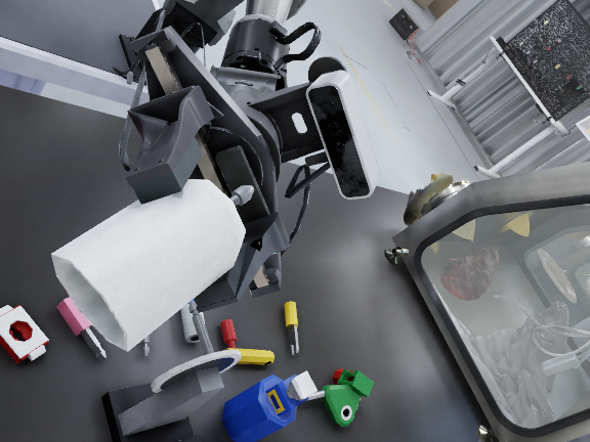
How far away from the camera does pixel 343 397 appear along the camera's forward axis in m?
0.72

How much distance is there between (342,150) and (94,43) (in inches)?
26.79

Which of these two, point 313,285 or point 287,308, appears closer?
point 287,308

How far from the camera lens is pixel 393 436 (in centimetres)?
79.8

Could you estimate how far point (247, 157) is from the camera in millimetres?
301

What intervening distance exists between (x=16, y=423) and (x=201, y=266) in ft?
1.12

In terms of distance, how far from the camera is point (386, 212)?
1247 mm

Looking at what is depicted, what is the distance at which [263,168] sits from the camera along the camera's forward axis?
1.009 ft

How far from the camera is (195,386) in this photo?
47.0 centimetres

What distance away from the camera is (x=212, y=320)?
676mm

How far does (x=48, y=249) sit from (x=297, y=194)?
51.3cm

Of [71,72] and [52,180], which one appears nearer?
[52,180]

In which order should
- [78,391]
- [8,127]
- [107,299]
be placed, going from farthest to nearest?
[8,127] → [78,391] → [107,299]

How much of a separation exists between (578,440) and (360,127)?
130.3 cm

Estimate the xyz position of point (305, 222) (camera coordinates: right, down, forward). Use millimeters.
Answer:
(20, 3, 967)

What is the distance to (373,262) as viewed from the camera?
3.484 ft

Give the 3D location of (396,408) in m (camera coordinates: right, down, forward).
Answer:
(0.162, 0.298, 0.842)

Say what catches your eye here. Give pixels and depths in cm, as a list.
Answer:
- red-and-white block (7,319): 48.7 cm
- yellow bar (255,354): 66.9 cm
- white faceted cylinder (129,291): 20.3 cm
- blue faceted cylinder (272,412): 56.6 cm
- pink rectangular block (79,327): 53.1 cm
